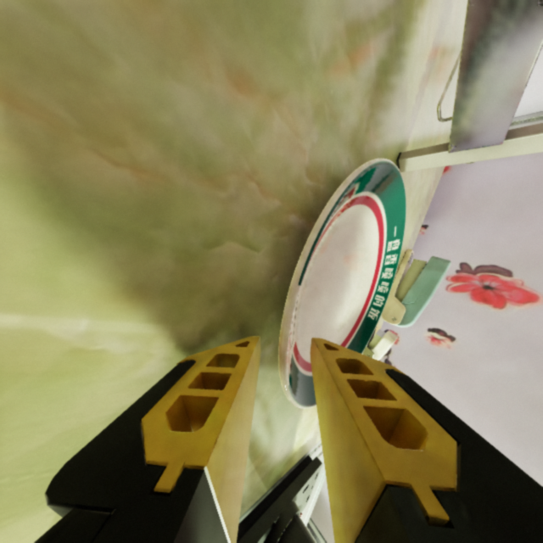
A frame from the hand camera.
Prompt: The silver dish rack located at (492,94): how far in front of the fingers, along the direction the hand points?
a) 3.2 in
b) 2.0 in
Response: a)

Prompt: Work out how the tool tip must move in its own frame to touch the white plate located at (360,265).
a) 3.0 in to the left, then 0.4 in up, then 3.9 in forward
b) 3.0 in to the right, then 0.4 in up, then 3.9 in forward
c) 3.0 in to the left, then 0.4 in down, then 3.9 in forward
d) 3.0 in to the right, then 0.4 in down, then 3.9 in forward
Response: b)

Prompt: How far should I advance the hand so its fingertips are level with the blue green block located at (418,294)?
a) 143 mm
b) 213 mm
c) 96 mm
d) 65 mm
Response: b)

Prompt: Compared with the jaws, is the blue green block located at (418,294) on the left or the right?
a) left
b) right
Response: b)

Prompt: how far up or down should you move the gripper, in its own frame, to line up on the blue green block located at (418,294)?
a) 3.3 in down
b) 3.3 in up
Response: a)

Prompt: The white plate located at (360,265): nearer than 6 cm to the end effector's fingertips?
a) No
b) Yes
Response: a)

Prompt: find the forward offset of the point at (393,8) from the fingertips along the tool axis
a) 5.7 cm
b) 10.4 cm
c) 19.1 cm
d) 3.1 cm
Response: b)

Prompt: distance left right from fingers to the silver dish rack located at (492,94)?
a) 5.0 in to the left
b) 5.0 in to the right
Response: b)

